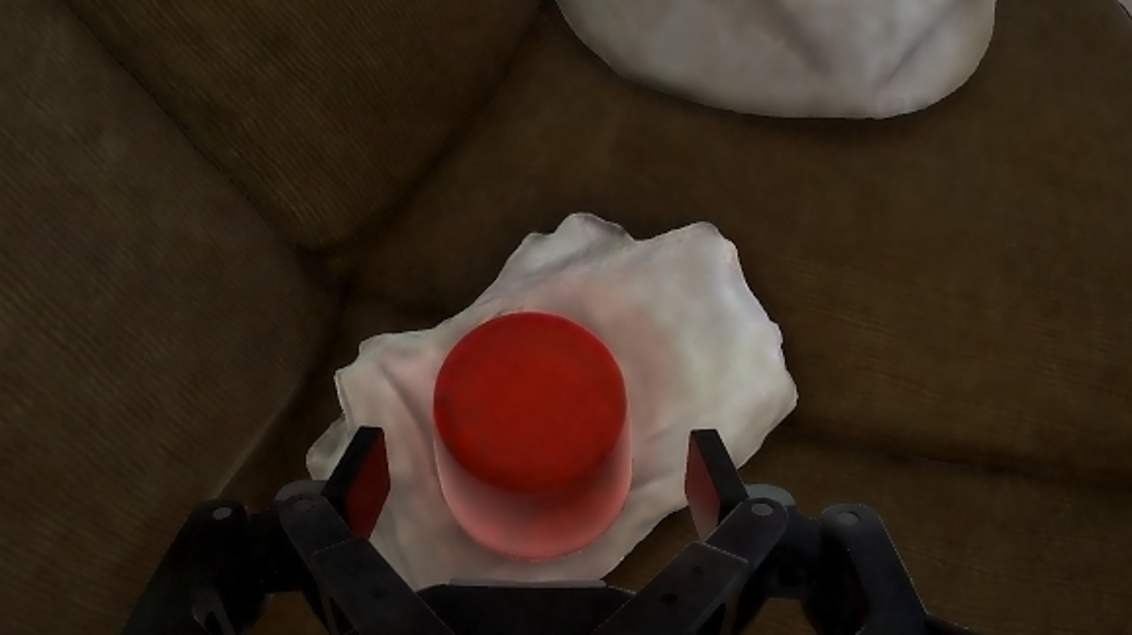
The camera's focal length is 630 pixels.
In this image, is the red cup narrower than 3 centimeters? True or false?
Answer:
False
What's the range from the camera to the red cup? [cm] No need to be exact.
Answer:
17 centimeters
